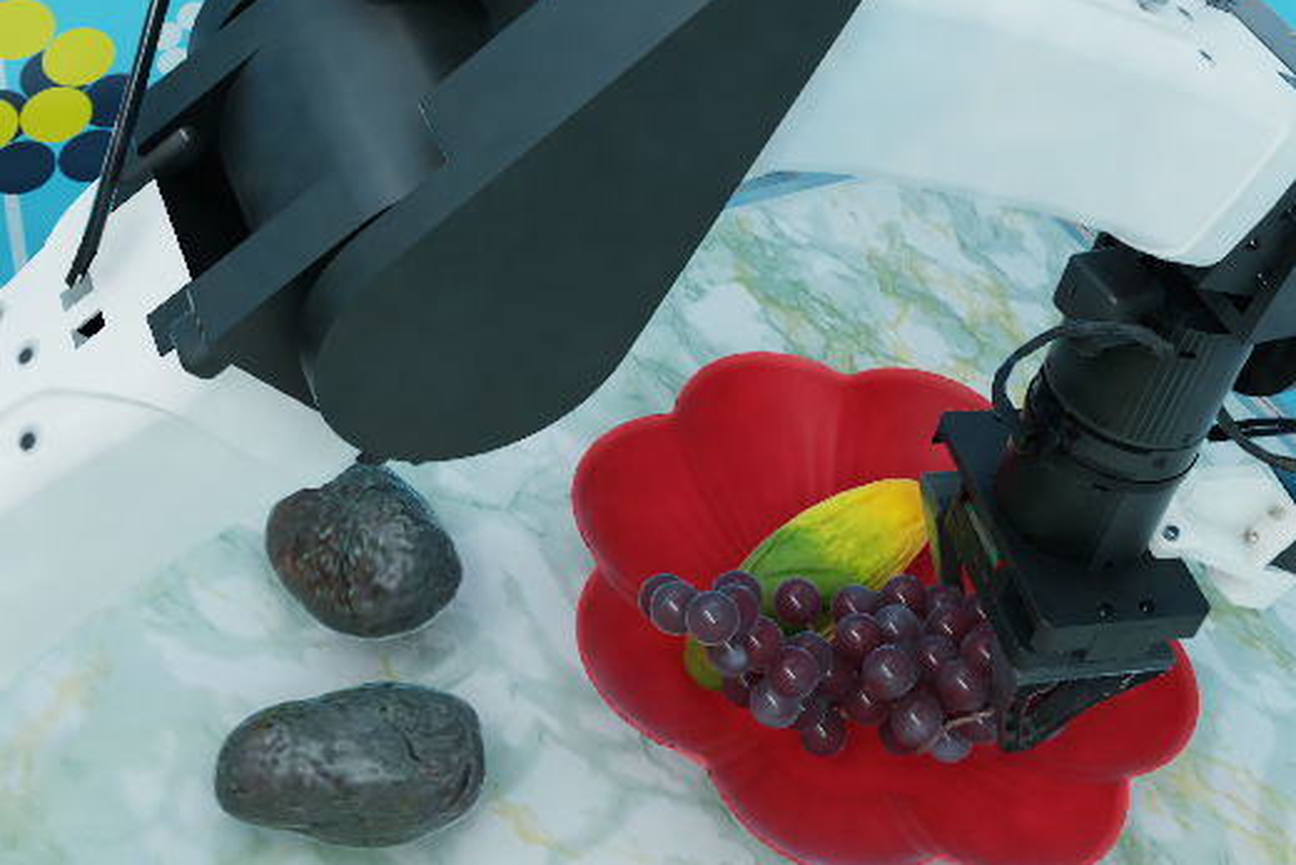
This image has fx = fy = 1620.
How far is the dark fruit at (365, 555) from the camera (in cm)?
57.2
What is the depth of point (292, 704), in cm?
53.2
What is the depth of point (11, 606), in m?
0.320
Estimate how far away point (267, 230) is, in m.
0.285
